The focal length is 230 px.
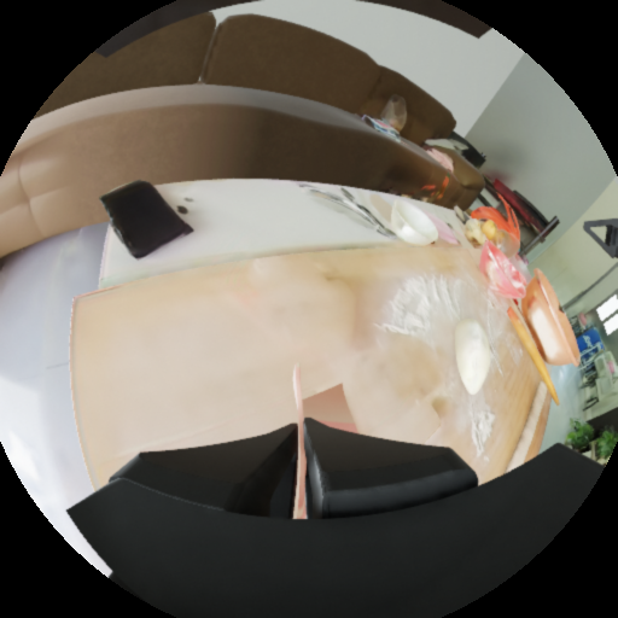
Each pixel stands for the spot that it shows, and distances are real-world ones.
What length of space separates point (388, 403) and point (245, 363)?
0.434 feet

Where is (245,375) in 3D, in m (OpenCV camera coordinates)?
(-0.048, 0.051, 0.166)

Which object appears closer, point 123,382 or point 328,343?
point 123,382

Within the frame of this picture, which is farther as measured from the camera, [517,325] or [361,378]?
[517,325]

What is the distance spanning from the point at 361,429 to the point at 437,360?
0.136 m

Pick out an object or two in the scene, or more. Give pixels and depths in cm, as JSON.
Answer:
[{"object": "red handled bowl", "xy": [503, 277], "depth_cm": 37.2}, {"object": "wooden rolling pin", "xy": [536, 360], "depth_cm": 35.5}, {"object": "pale oval dough ball", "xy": [474, 367], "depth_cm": 22.7}, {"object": "small white container", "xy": [421, 226], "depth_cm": 42.0}]

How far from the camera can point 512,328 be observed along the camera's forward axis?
38.3 cm

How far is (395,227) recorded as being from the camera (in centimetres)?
38.2

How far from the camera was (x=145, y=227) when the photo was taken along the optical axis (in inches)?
8.28

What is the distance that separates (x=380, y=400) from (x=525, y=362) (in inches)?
17.50

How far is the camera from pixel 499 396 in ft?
0.841

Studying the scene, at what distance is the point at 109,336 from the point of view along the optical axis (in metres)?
0.137

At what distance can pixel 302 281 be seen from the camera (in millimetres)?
232

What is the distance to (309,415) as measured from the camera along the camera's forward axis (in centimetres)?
11.6

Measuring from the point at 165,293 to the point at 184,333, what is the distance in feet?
0.139

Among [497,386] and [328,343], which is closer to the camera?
[328,343]

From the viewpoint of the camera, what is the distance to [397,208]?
0.403 m

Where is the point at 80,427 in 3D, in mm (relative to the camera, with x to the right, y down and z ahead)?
(-168, 87, 93)
